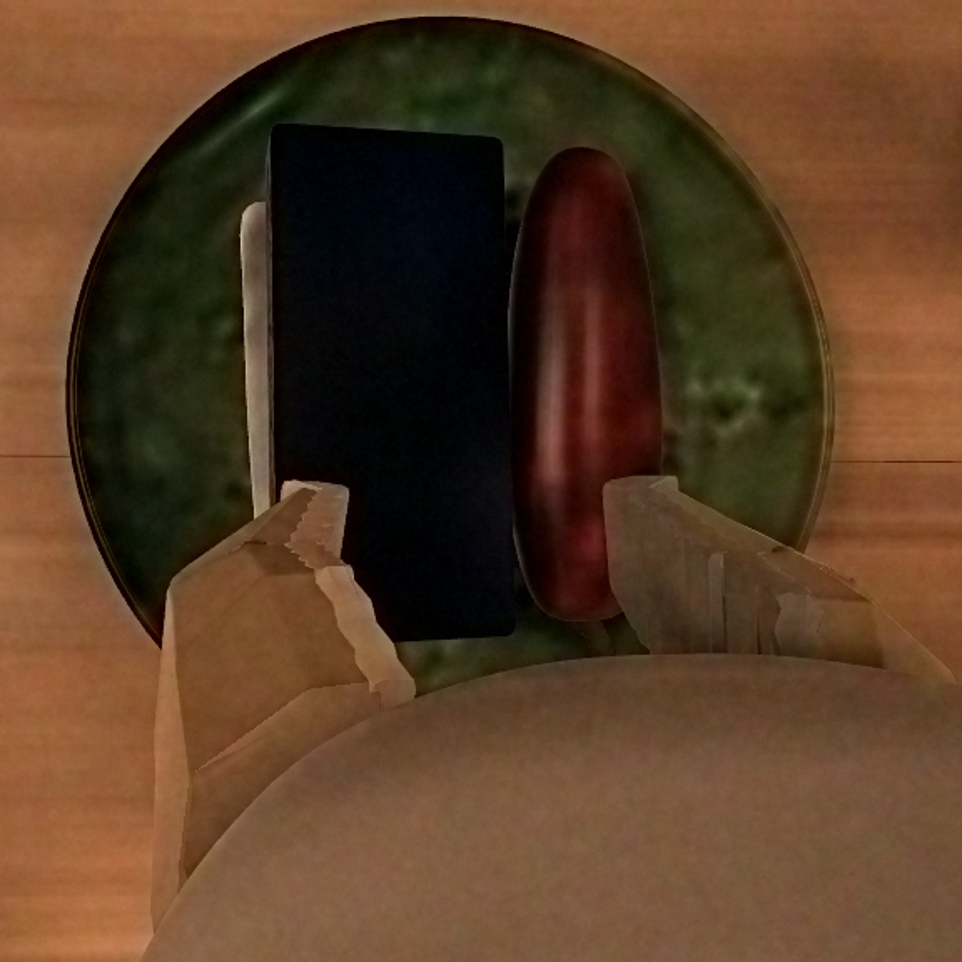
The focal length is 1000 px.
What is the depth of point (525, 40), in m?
0.267
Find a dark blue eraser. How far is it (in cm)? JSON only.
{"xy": [406, 440], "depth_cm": 24.4}
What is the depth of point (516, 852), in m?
0.050
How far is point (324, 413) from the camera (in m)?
0.240
